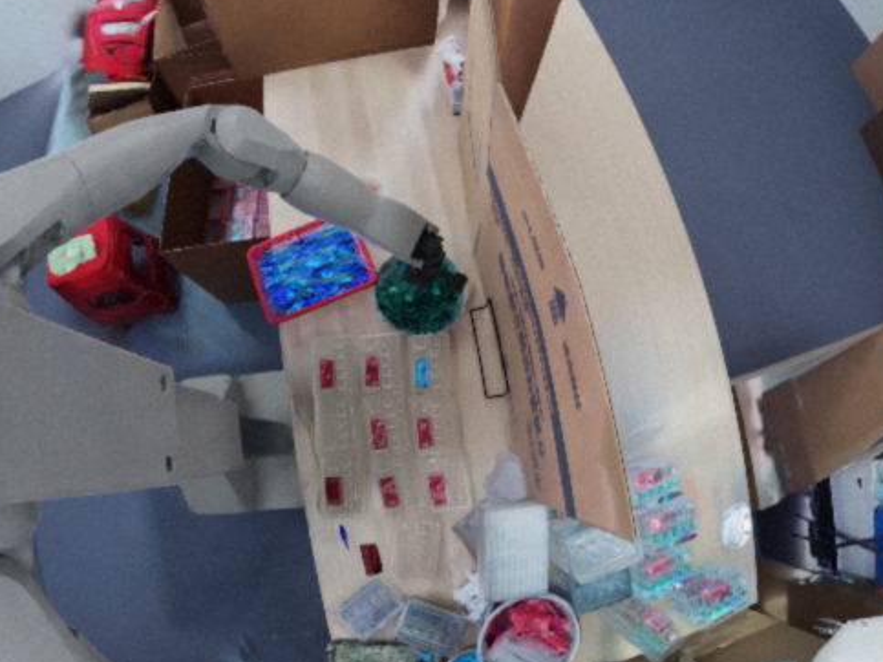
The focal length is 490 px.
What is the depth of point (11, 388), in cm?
33.6
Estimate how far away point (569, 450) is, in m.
0.69
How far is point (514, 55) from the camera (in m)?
1.11
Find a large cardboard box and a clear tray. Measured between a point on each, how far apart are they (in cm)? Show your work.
Large cardboard box: pixel (509, 266), depth ~ 89.9 cm
Clear tray: pixel (384, 353), depth ~ 124.8 cm
Offset in the image plane ~ 31.3 cm
Depth offset = 124.8 - 89.9 = 34.9 cm
Distance = sqrt(offset in the image plane**2 + depth offset**2) = sqrt(31.3**2 + 34.9**2) = 46.9 cm
